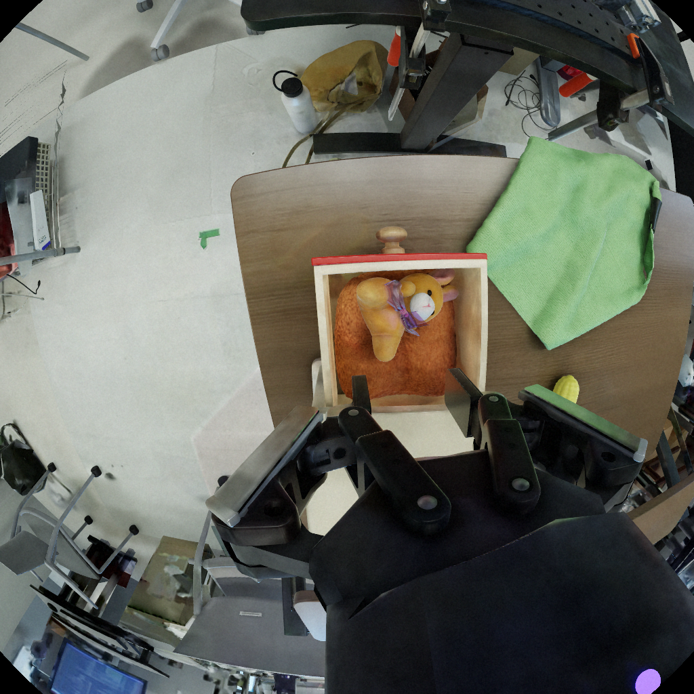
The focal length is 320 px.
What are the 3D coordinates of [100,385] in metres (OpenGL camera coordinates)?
(-1.087, -0.172, -1.103)

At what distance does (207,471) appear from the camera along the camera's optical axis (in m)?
1.23

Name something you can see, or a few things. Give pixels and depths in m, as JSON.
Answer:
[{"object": "flask", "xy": [303, 118], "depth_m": 0.698}, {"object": "orange toy", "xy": [390, 308], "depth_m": 0.204}, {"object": "green cloth", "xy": [539, 236], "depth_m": 0.257}]

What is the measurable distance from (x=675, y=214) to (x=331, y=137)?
2.788 ft

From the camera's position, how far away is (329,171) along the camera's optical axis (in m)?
0.25

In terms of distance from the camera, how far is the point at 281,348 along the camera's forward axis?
0.30 meters

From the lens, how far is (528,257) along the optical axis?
10.62 inches

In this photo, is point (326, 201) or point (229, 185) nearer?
point (326, 201)

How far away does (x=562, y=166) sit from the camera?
0.749ft

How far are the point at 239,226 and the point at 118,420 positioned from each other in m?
1.37

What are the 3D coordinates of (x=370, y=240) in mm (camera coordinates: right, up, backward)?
(21, 94, -270)

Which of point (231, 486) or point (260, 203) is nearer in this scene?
point (231, 486)

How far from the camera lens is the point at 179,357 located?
1056 mm

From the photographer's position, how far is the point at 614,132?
0.74 meters

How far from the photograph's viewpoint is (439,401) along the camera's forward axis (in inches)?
10.36

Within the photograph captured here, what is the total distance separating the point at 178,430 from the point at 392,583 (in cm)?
134.5

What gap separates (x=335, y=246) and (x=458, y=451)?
19.7cm

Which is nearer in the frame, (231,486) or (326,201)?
(231,486)
